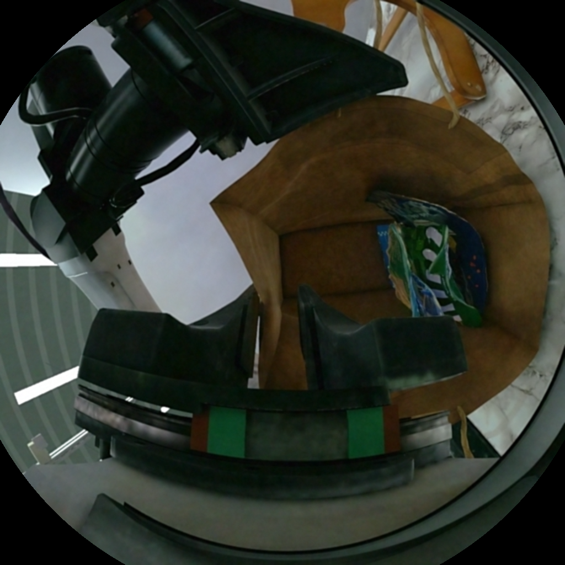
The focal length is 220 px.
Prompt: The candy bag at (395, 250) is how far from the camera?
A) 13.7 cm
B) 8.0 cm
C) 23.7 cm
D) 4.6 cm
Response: C)

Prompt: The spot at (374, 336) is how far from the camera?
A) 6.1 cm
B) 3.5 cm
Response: B)

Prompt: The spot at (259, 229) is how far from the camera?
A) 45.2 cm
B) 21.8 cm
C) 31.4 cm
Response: B)

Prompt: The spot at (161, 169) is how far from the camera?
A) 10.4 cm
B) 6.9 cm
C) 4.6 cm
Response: A)

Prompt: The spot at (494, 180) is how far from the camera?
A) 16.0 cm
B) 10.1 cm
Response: B)

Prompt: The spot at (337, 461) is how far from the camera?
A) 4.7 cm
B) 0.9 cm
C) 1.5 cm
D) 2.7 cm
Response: D)

